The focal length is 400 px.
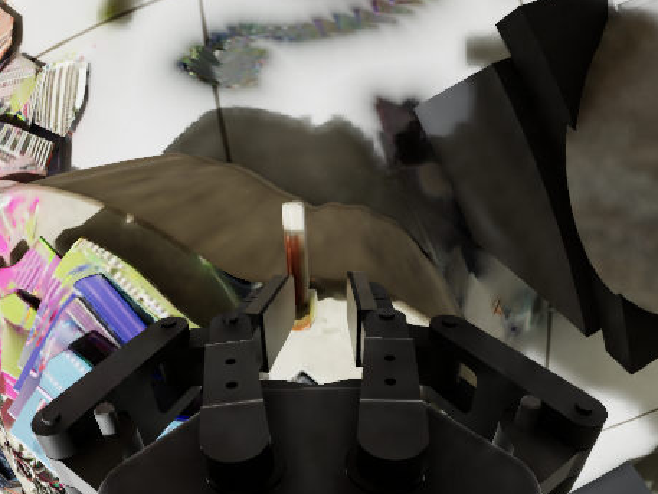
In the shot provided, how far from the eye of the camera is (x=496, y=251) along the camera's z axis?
0.302m

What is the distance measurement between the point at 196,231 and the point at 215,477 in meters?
0.149

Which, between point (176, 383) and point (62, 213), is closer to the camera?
point (176, 383)

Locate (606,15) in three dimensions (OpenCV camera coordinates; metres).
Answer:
(0.106, -0.093, 0.111)

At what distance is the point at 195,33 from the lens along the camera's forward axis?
13.02 inches

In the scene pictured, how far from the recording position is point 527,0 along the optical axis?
312 mm

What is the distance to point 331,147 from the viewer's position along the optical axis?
35.7cm

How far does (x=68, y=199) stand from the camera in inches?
6.46

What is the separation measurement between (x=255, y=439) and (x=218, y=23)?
374 mm

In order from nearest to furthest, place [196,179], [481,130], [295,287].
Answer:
1. [295,287]
2. [481,130]
3. [196,179]

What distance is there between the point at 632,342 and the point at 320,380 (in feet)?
0.494

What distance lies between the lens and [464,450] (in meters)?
0.065

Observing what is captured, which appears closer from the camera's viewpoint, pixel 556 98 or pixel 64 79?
pixel 556 98

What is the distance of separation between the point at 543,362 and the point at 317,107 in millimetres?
373

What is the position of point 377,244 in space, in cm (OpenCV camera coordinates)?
(3.1, -0.2, 25.3)

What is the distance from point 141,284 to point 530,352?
417mm

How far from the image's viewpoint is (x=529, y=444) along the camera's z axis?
0.072 meters

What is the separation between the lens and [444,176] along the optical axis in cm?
36.1

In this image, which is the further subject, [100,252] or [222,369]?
[100,252]

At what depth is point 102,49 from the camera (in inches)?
13.09

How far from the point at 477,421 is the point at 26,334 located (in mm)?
186

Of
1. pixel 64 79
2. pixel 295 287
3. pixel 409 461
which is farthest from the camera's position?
pixel 64 79

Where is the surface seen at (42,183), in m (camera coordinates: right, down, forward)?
(-0.148, -0.036, 0.170)
